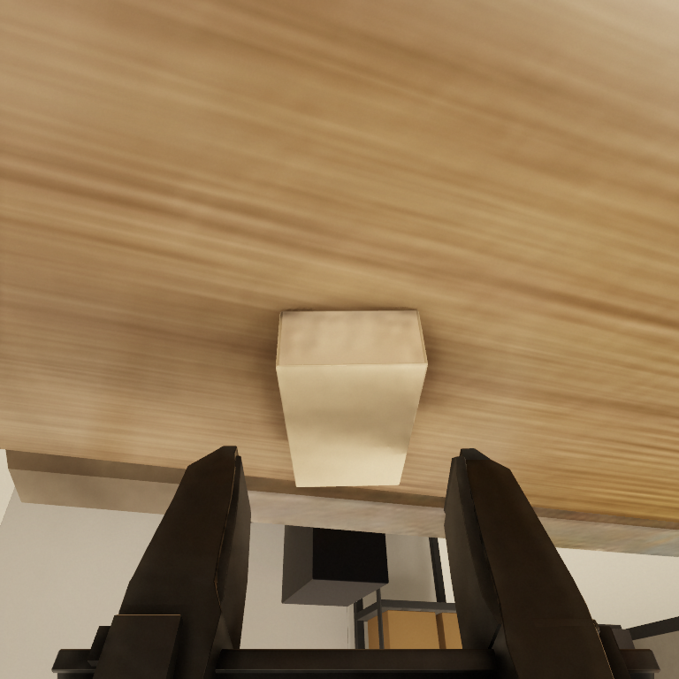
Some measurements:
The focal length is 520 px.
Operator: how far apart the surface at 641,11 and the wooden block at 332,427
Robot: 9.2 centimetres.
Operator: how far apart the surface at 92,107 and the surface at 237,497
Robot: 7.3 centimetres.
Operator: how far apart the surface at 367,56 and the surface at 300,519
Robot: 18.0 centimetres.
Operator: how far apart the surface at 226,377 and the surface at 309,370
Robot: 3.6 centimetres.
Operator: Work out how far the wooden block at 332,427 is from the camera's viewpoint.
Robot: 12.1 centimetres.
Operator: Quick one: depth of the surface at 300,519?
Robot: 21.0 centimetres.
